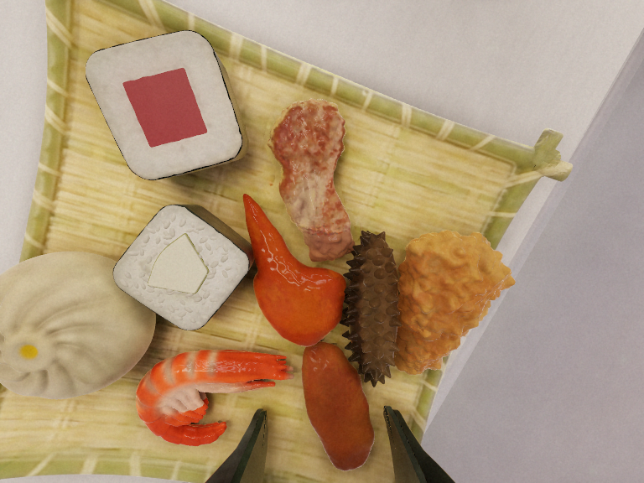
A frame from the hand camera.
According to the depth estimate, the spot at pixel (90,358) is 3.9 inches from the camera.
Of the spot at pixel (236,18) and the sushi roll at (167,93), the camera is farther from the spot at pixel (236,18).
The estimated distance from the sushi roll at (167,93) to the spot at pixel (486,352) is 10.6 inches.
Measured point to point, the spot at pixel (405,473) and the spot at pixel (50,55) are 8.4 inches apart.
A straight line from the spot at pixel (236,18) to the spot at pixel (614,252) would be 10.1 inches long.
